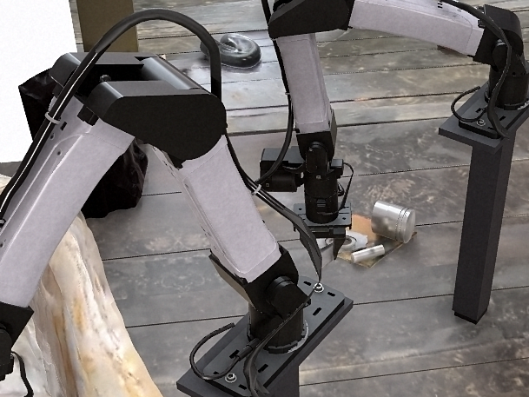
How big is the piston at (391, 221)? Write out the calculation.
Physical size ≈ 8.9 cm
Endpoints: (371, 215), (414, 228)
Size in the image = √((414 - 371)² + (228 - 215)²) = 45 px
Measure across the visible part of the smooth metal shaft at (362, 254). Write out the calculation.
Physical size ≈ 6.8 cm
Endpoints: (350, 258), (383, 248)
Size in the image = √((383 - 350)² + (258 - 248)²) = 34 px
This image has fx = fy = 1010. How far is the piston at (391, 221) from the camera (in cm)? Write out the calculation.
Depth = focal length · physical size / size in the image = 1010 · 8.9 / 45 = 199.8 cm
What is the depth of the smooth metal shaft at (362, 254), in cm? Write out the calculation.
Depth = focal length · physical size / size in the image = 1010 · 6.8 / 34 = 202.0 cm
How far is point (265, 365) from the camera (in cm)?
114.0
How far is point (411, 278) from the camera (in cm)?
194.4
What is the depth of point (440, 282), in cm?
193.6
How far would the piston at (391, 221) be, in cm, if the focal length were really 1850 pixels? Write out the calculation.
Depth = focal length · physical size / size in the image = 1850 · 8.9 / 45 = 365.9 cm
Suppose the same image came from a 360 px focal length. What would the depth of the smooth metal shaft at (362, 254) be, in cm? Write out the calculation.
Depth = focal length · physical size / size in the image = 360 · 6.8 / 34 = 72.0 cm
